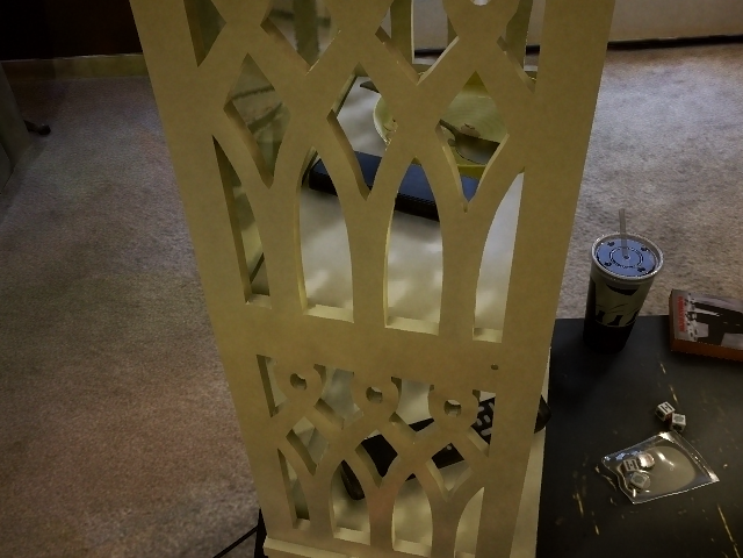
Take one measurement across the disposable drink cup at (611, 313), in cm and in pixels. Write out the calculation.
Real size ~ 6.5 cm
Edges: (586, 307), (635, 319)
Size in the image = sqrt((635 - 586)**2 + (319 - 307)**2) = 50 px
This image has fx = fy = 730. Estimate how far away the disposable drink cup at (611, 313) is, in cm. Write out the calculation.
Depth = focal length * real size / size in the image = 730 * 6.5 / 50 = 94.9 cm
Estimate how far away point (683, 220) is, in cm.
184.5
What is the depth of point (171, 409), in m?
1.455
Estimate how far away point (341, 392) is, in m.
0.862
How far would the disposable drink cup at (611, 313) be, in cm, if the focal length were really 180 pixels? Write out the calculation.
Depth = focal length * real size / size in the image = 180 * 6.5 / 50 = 23.4 cm
